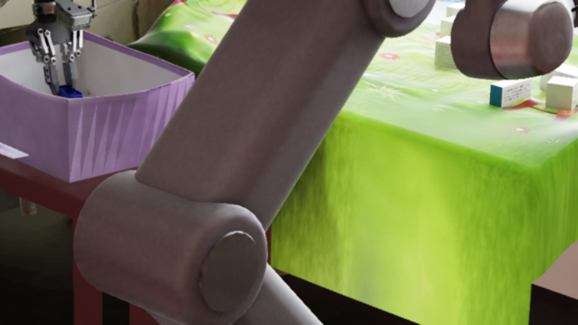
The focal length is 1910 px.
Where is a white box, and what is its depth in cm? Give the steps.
Position in the image: (562, 96)
Opposite edges: (560, 109), (564, 77)
Apparent size = √((564 − 560)² + (109 − 77)²) = 32 px
Actual size ≈ 5.1 cm
Distance = focal length × actual size / apparent size = 1910 × 5.1 / 32 = 304.4 cm
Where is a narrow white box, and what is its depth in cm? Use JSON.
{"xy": [503, 93], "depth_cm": 286.5}
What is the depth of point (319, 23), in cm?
231.0
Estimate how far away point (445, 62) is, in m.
3.06
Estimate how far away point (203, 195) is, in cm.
223.8
